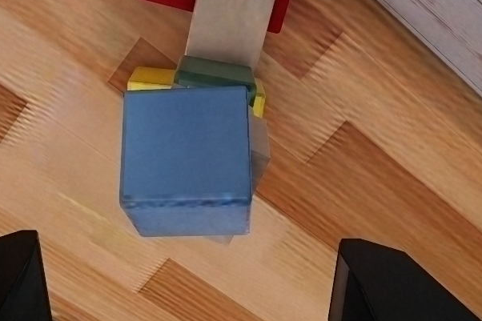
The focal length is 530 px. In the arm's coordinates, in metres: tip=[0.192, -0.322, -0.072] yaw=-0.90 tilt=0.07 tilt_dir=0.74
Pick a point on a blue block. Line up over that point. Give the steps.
Blue block: pixel (170, 154)
Where the gripper would land: (192, 216)
Offset right in the image ≈ -0.005 m
Offset up in the image ≈ 0.014 m
Image right, in the arm's axes = (cos(yaw), sin(yaw)) = (cos(-0.90), sin(-0.90)) = (0.622, -0.783)
Image up, in the arm's axes = (-sin(yaw), cos(yaw)) = (0.783, 0.622)
Move = offset right × image right + offset up × image up = -0.005 × (0.622, -0.783) + 0.014 × (0.783, 0.622) = (0.008, 0.013) m
Goal = tip + move = (0.192, -0.322) + (0.008, 0.013) = (0.200, -0.309) m
Length of the move = √(0.008² + 0.013²) = 0.015 m
Lined up before moving (within 0.02 m)? 0.015 < 0.02, so yes
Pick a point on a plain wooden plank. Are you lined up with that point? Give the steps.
Plain wooden plank: pixel (237, 22)
Where the gripper would land: (192, 216)
Offset right in the image ≈ 0.016 m
Offset up in the image ≈ 0.030 m
Image right, in the arm's axes = (cos(yaw), sin(yaw)) = (cos(-0.90), sin(-0.90)) = (0.622, -0.783)
Image up, in the arm's axes = (-sin(yaw), cos(yaw)) = (0.783, 0.622)
Move = offset right × image right + offset up × image up = 0.016 × (0.622, -0.783) + 0.030 × (0.783, 0.622) = (0.033, 0.006) m
Goal = tip + move = (0.192, -0.322) + (0.033, 0.006) = (0.225, -0.316) m
Length of the move = √(0.033² + 0.006²) = 0.034 m
Lined up (within 0.02 m)? 0.034 ≥ 0.02, so no
